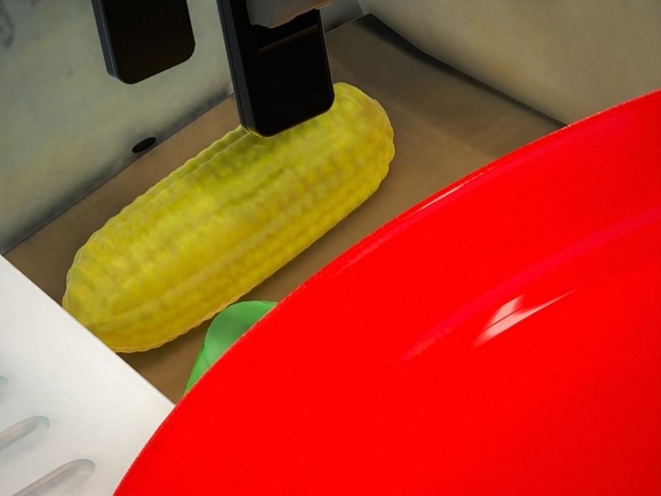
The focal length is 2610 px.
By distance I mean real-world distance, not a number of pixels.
Let me check the distance from the spot at pixel (630, 259) to the spot at pixel (48, 350). No need to be exact.
Answer:
10 cm
Let me check the distance from the yellow corn @ (177, 283) to the spot at pixel (616, 64). No need to be exact.
Answer:
11 cm
Let me check the distance from the spot at pixel (110, 279) to the spot at pixel (419, 81). No need to be exact.
Answer:
11 cm
Let me check the distance from the spot at pixel (328, 327) to the spot at pixel (244, 47). No need to be exact.
Answer:
20 cm
Which sits closer to the camera, the yellow corn @ (177, 283) or the spot at pixel (48, 350), in this frame?
Answer:
the spot at pixel (48, 350)
What is the depth value of the spot at pixel (244, 47)? No need to be exact.
Answer:
55 cm
How far off is the spot at pixel (110, 279) from whoever took this picture? No need to be exact.
Answer:
58 cm
